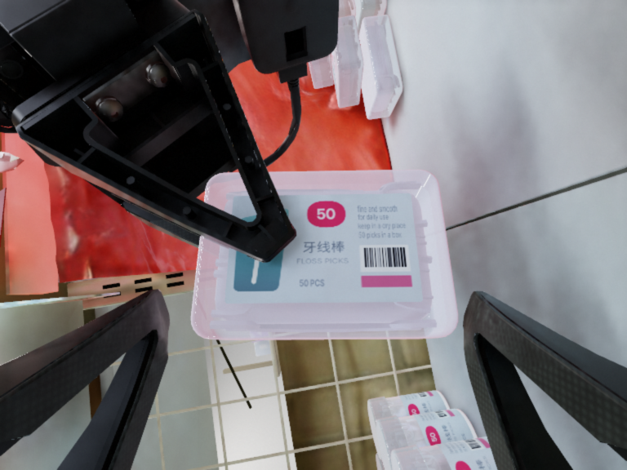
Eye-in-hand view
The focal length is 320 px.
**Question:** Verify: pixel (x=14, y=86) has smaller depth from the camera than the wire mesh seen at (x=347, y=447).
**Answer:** yes

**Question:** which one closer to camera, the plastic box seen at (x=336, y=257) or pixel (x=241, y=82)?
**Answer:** the plastic box seen at (x=336, y=257)

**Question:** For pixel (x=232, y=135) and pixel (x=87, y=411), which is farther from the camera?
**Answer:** pixel (x=87, y=411)

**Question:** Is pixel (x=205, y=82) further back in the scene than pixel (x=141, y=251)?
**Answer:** no

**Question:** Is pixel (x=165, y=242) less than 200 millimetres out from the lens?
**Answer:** no

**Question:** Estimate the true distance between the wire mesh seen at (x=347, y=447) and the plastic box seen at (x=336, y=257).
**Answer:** about 332 millimetres

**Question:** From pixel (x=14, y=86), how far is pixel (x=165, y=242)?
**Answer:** about 231 millimetres

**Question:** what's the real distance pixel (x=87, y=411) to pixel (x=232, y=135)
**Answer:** about 350 millimetres

